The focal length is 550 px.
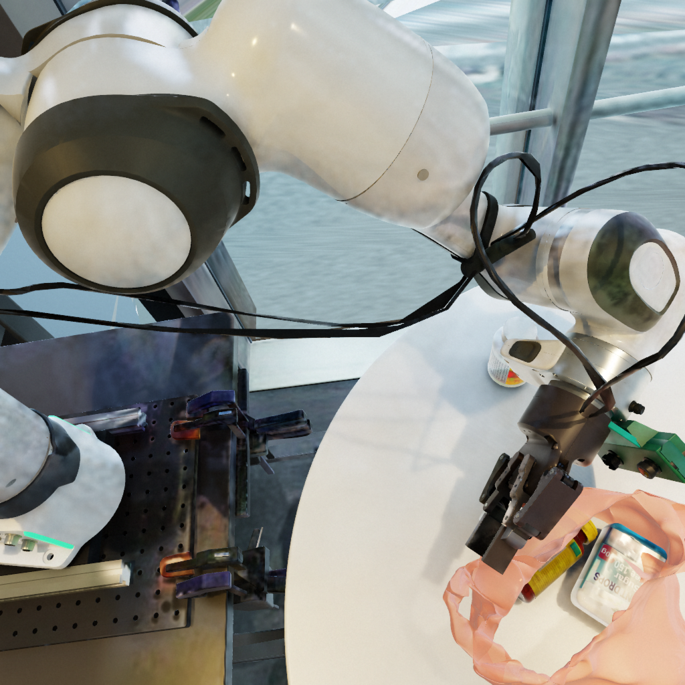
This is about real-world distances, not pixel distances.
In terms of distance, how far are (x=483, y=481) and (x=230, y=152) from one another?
0.516m

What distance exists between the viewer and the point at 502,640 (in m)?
0.573

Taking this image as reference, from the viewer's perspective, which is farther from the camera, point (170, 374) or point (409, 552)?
point (170, 374)

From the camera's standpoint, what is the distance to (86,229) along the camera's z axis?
0.840ft

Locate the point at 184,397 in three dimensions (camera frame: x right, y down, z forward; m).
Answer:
(-0.230, 0.081, 0.805)

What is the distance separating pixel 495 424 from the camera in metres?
0.697

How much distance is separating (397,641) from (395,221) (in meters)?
0.452

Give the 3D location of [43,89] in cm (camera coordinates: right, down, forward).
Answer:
(-15.1, -12.7, 27.8)

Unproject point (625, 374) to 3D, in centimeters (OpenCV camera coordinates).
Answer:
(18.2, 2.0, 35.3)

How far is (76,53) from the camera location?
28.5 cm

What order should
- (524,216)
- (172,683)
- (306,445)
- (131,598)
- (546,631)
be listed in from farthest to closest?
1. (306,445)
2. (131,598)
3. (172,683)
4. (546,631)
5. (524,216)

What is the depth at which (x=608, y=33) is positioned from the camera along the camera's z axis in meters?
0.981

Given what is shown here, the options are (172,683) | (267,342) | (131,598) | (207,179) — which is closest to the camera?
(207,179)

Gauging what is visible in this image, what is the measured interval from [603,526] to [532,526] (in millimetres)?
209

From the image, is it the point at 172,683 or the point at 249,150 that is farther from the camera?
the point at 172,683

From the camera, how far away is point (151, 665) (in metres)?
0.638

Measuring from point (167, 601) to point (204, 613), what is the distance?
4.7cm

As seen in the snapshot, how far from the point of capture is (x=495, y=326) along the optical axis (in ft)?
2.533

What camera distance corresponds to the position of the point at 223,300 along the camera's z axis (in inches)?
72.52

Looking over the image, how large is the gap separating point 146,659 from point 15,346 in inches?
21.94

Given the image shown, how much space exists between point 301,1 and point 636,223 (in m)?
0.321

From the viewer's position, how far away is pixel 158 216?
0.859ft

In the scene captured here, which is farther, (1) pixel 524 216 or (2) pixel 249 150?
(1) pixel 524 216
